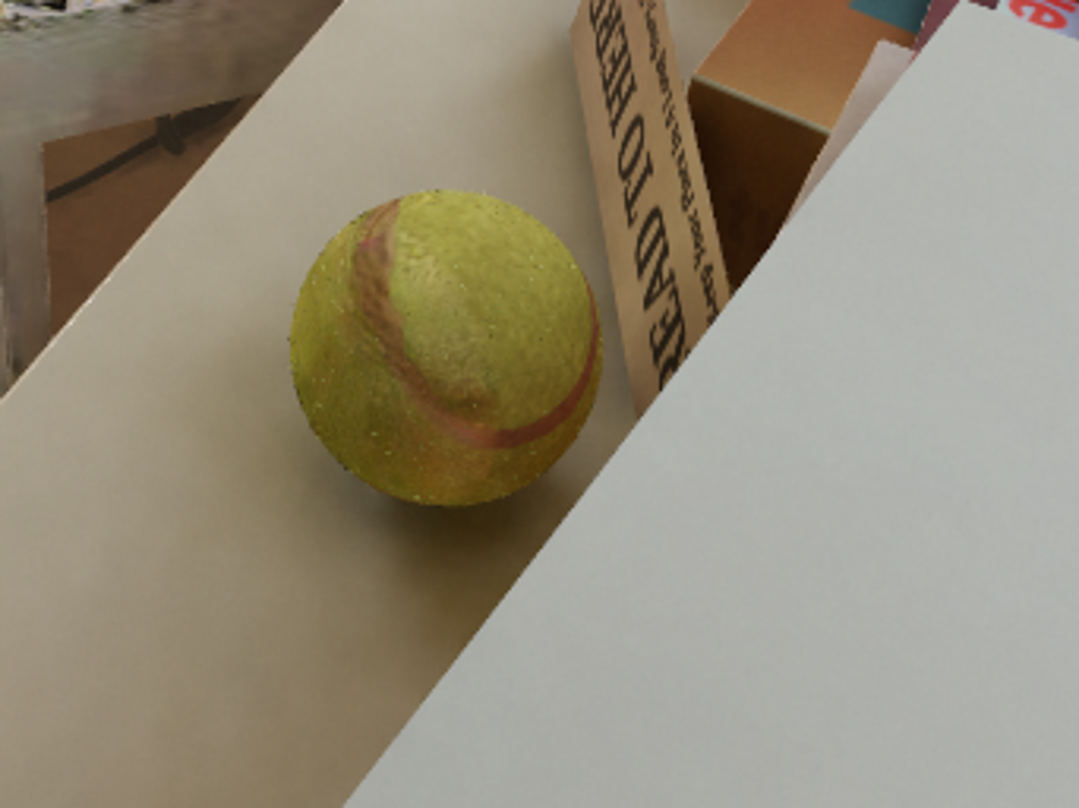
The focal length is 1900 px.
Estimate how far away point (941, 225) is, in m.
0.28
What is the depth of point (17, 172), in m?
0.71
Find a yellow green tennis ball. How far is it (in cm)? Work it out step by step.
Position in the image: (392, 383)
Opposite edges: (444, 189), (444, 504)
Size in pixels = 504 - 189 = 315 px
Real size ≈ 6.1 cm
Distance = focal length * real size / size in pixels = 1900 * 6.1 / 315 = 36.8 cm
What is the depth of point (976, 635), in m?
0.23
